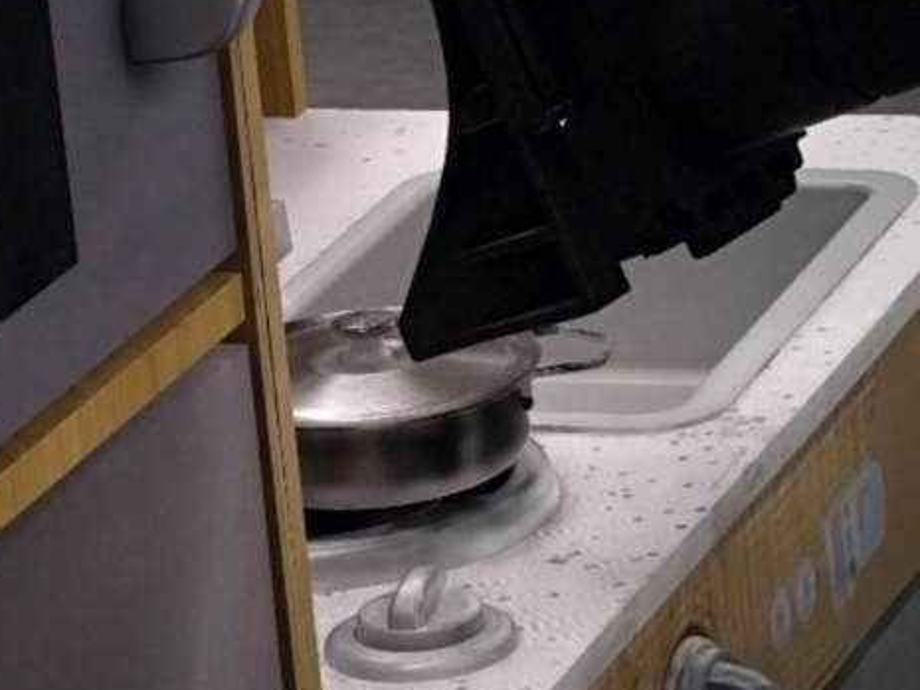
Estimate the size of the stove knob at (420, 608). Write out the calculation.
Actual size ≈ 3.5 cm
Endpoints: (356, 619), (480, 599)
Apparent size = √((480 - 356)² + (619 - 599)²) = 126 px
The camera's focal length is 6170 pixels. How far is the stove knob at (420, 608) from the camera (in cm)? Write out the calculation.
Distance = focal length × actual size / apparent size = 6170 × 3.5 / 126 = 171.4 cm
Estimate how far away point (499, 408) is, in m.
1.768
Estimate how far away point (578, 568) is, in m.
1.753
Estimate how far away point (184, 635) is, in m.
1.445
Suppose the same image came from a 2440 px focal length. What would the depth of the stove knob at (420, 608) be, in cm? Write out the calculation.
Distance = focal length × actual size / apparent size = 2440 × 3.5 / 126 = 67.8 cm
